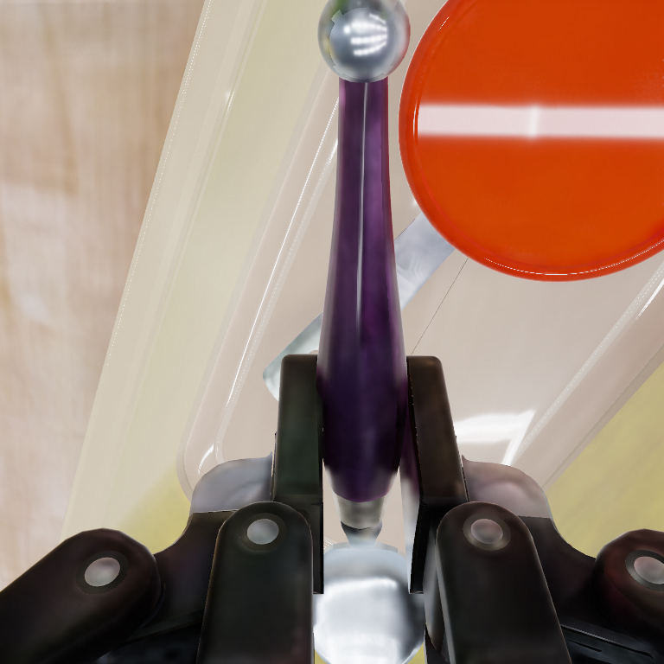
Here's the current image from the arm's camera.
Judging by eye, the surface at (200, 541) is 8cm from the camera.
The depth of the surface at (489, 192) is 12cm.
The distance from the surface at (98, 596) to the surface at (489, 192) is 9cm.
The estimated depth of the surface at (401, 151) from the camera is 12cm.
From the lens, the surface at (510, 161) is about 12cm away.
The surface at (189, 610) and the surface at (510, 161) sit about 9cm from each other.
The surface at (401, 151) lies at a distance from the surface at (200, 541) of about 8cm.
The surface at (233, 533) sits 8cm from the camera.
